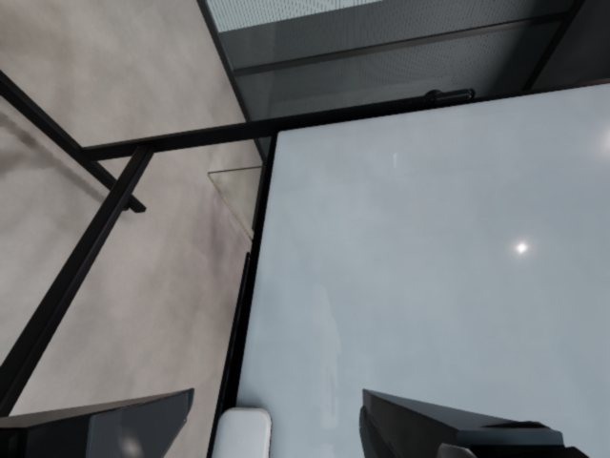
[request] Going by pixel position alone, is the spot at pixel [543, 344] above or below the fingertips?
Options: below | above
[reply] above
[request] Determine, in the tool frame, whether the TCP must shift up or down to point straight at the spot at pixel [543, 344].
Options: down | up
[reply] down
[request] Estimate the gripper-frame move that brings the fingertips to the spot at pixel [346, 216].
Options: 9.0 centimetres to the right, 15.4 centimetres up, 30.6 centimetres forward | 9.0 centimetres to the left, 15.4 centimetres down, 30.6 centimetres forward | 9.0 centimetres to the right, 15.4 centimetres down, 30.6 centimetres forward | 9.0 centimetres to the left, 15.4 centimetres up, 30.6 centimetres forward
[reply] 9.0 centimetres to the right, 15.4 centimetres up, 30.6 centimetres forward
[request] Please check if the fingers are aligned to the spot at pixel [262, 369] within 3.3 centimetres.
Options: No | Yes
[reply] No
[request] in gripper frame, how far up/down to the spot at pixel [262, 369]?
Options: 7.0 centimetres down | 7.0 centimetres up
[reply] 7.0 centimetres down
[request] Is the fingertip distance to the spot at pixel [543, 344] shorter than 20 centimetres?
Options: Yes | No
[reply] No
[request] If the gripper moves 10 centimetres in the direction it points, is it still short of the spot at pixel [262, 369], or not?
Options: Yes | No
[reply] Yes
